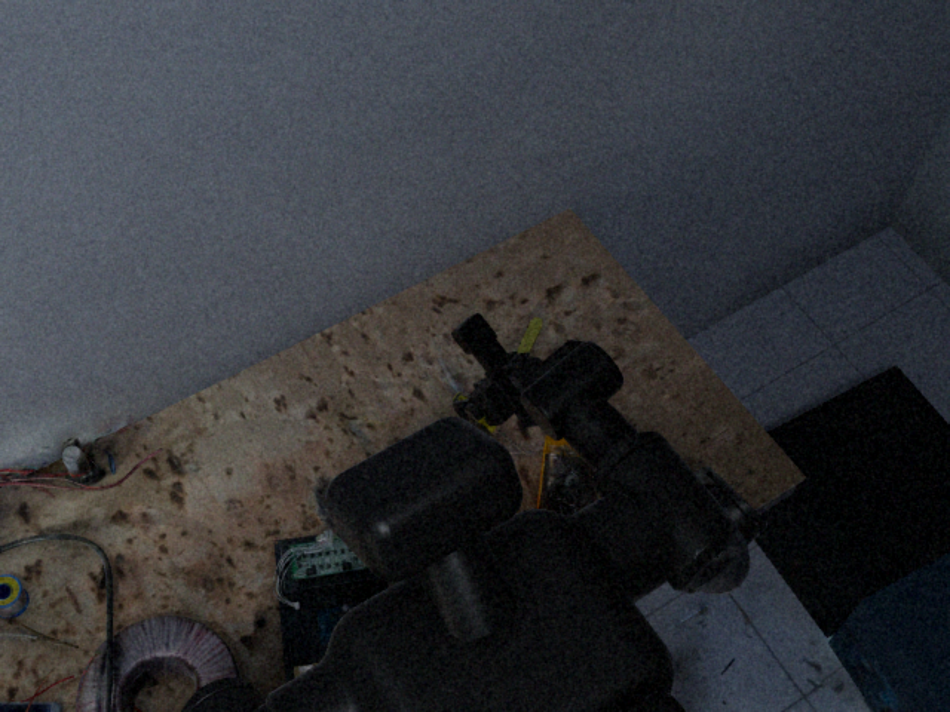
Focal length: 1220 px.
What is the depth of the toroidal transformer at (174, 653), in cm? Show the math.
Actual span: about 14.3 cm
Opposite edges: (113, 675), (222, 637)
Span in the image = sqrt((222 - 113)^2 + (675 - 637)^2) = 115 px
Distance from the camera = focal length * actual span / span in the image = 1220 * 14.3 / 115 = 151.7 cm
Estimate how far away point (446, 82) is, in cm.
166.7
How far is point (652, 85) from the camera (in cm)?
196.4
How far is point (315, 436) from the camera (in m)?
1.854
